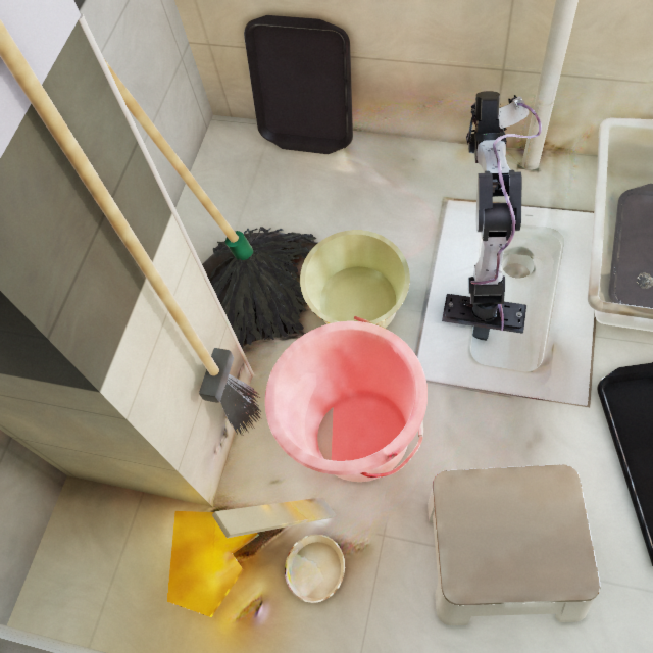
**What's the range from the camera to the olive tub at (346, 281)?
A) 1.01 m
B) 2.00 m**
B

**Could you estimate how far the small stool at (494, 554) is from the camera?
A) 0.91 m
B) 1.41 m**
B

**is the surface at (82, 379) nearer to camera compared to the yellow dustpan at (207, 554)
A) No
B) Yes**
B

**does the black tray at (294, 48) exceed 4 m in distance from the camera
A) No
B) Yes**
A

**The cream dish at (316, 583) vs the surface at (28, 12): is the first one nearer the camera?
A) Yes
B) No**
B

**What's the depth to the broom at (217, 364)?
A) 3.04 m
B) 1.49 m**
B

